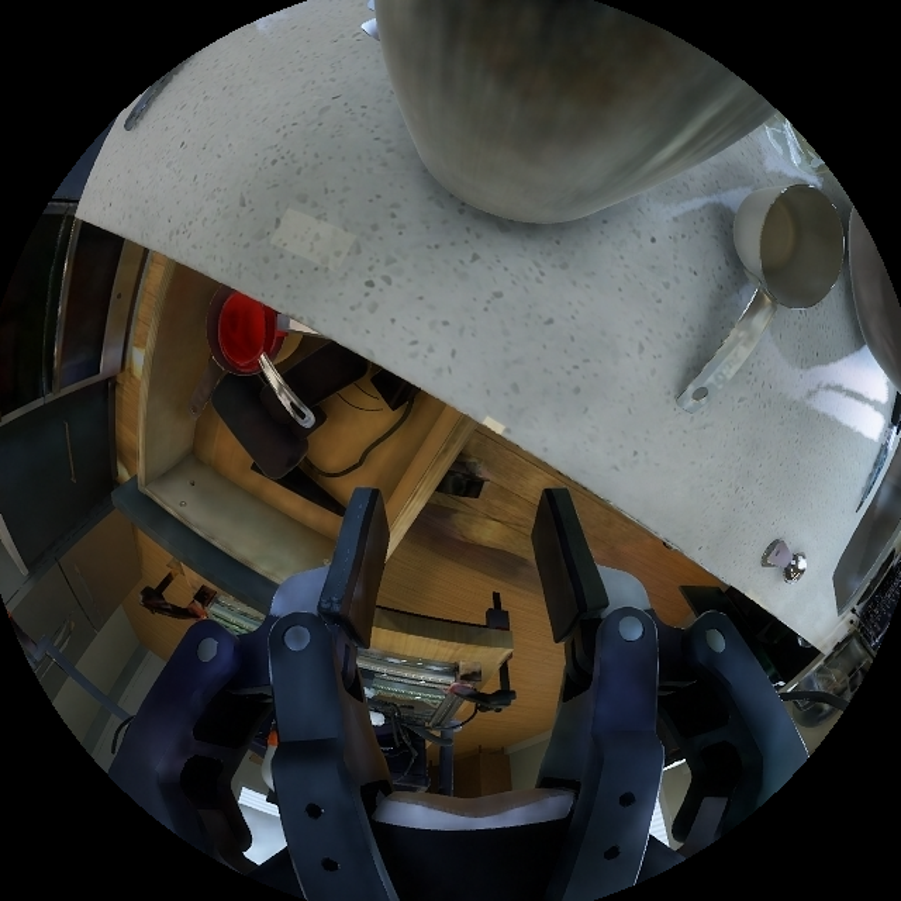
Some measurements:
sideways offset of the red measuring cup at 245,347 from fingertips - 18.9 cm to the left
pixel 242,362 side relative to gripper (left/right) - left
left or right from the jaws to pixel 414,500 - left
pixel 217,511 lateral offset from jaws - 24.6 cm to the left
